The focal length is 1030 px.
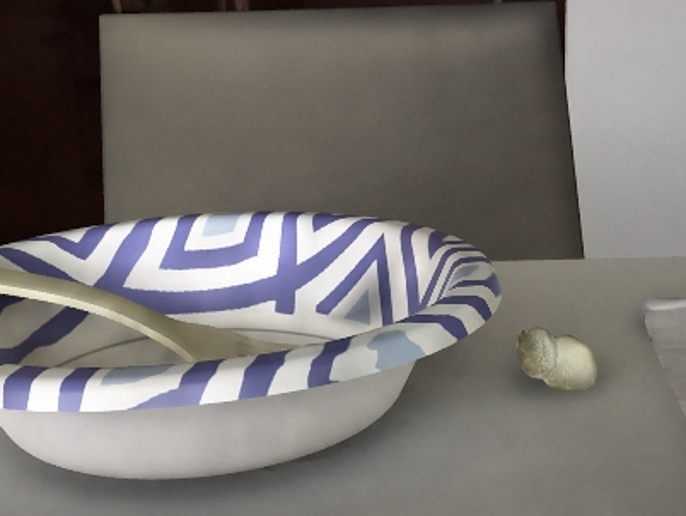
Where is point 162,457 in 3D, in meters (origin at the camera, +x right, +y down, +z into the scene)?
(-0.038, 0.042, 0.219)

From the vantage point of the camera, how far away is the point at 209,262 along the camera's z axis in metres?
0.323

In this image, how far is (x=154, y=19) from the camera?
86.4cm

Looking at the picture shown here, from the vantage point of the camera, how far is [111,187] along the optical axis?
0.857 metres

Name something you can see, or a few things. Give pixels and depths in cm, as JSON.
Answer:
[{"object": "utensil", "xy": [169, 335], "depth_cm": 27.0}]

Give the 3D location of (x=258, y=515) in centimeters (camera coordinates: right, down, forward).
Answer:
(-1.8, 5.4, 21.4)

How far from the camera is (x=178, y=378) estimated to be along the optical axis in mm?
193

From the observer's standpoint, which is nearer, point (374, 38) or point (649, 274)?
point (649, 274)

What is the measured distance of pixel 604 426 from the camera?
24.5 centimetres

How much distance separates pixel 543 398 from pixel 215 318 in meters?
0.109

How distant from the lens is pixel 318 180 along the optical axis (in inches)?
34.55

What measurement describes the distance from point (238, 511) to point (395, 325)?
51 millimetres

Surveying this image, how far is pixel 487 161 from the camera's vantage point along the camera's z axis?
88.7 centimetres

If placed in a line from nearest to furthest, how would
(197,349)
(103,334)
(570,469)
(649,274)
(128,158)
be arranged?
1. (570,469)
2. (197,349)
3. (103,334)
4. (649,274)
5. (128,158)

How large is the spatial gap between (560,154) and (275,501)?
0.714m

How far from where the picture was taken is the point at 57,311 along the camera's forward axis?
30.0cm

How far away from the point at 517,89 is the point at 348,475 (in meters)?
0.704

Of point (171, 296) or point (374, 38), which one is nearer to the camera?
point (171, 296)
